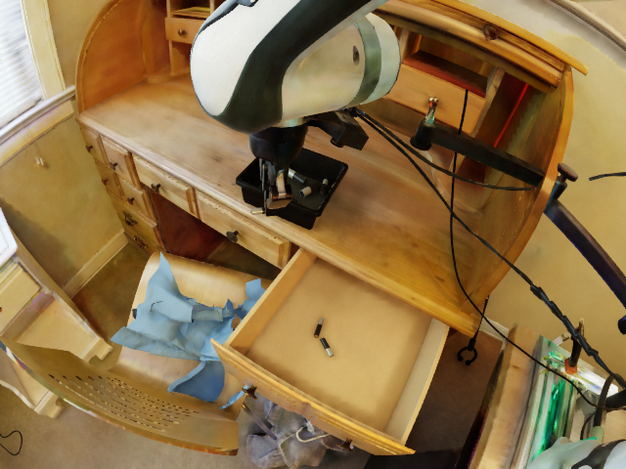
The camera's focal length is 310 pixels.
(1) depth of the blue cloth @ (175, 332)
Solution: 0.630 m
(2) depth of the surface at (347, 312)
Solution: 0.643 m
(3) depth of the surface at (107, 122)
Solution: 0.726 m
(4) depth of the surface at (478, 400)
Solution: 1.089 m
